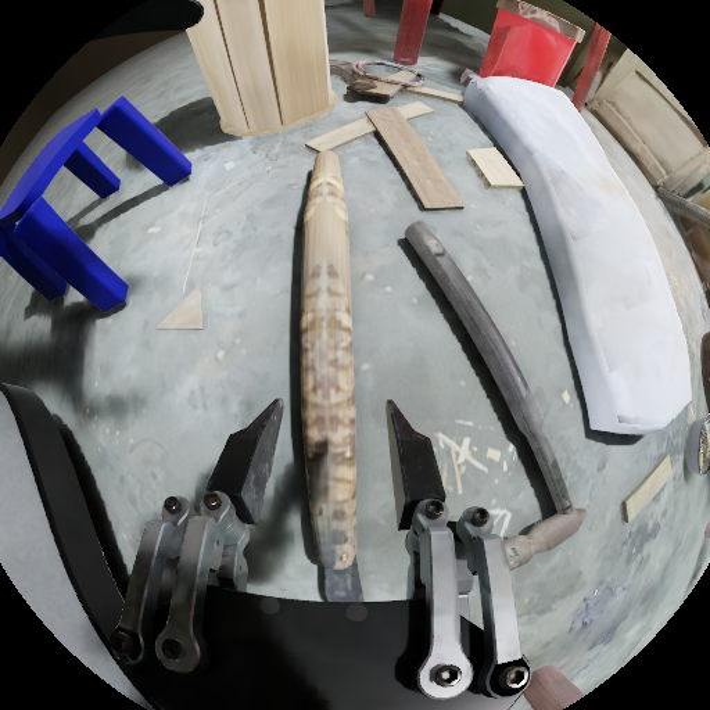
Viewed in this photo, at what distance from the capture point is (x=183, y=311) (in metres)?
0.237

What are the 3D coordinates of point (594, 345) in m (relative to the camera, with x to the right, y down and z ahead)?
(0.228, -0.009, 0.203)

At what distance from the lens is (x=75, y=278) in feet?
0.576

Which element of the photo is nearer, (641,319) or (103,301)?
(641,319)

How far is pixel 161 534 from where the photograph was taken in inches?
1.96

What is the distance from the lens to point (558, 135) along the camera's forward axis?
230 mm

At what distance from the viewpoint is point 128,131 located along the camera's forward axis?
167 millimetres

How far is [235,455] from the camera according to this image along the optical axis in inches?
3.43

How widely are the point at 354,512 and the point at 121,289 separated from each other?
1.033ft

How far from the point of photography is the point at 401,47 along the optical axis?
1.076 ft

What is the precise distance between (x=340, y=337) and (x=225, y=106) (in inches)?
15.79

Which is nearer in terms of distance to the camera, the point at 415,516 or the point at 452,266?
the point at 415,516

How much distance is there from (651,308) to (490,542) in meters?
0.310

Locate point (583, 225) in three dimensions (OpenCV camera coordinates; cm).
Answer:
(24.4, -13.9, 21.1)

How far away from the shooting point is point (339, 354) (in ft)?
0.652

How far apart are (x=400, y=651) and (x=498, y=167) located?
1.410ft

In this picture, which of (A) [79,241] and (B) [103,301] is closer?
(A) [79,241]

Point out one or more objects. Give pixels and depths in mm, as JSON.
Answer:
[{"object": "sickle", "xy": [318, 348], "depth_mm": 197}, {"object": "low blue stool", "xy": [68, 255], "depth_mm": 153}, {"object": "hammer", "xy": [454, 289], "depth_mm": 223}, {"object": "wooden slat", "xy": [436, 189], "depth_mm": 266}]
